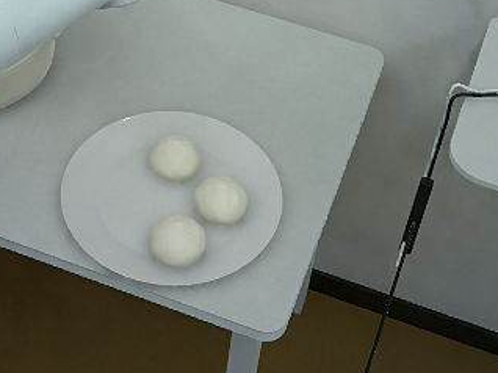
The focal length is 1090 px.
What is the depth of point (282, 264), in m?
1.506
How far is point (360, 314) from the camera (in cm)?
233.0
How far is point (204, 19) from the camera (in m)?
1.850
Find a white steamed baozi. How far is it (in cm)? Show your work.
Pixel: (182, 235)
Opposite edges: (150, 241), (204, 241)
Size in the image = 204 - 150 = 54 px
Real size ~ 7.3 cm
Distance from the camera = focal length * real size / size in the image = 1090 * 7.3 / 54 = 147.4 cm
